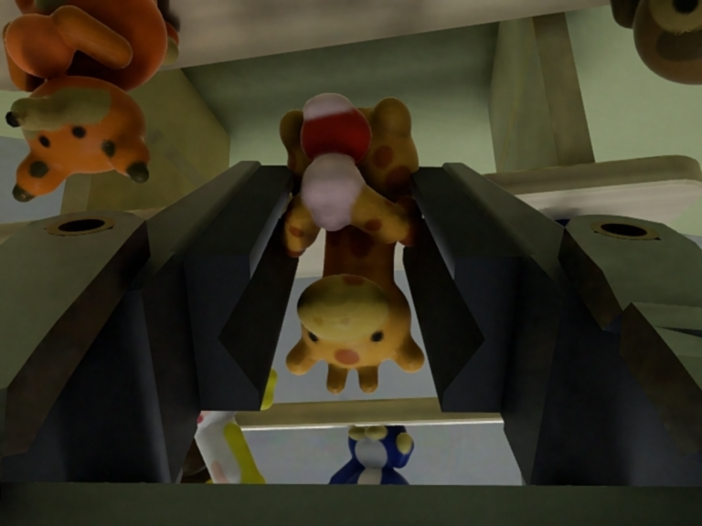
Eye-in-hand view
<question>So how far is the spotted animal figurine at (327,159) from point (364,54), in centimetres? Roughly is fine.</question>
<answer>approximately 14 cm</answer>
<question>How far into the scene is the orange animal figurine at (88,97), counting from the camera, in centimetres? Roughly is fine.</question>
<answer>approximately 10 cm</answer>
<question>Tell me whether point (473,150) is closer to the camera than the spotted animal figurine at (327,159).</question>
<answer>no</answer>
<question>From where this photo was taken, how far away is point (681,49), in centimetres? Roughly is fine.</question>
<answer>approximately 9 cm</answer>
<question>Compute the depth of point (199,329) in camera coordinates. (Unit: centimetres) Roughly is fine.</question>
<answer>approximately 6 cm</answer>
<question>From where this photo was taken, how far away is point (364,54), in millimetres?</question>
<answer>approximately 213 mm</answer>
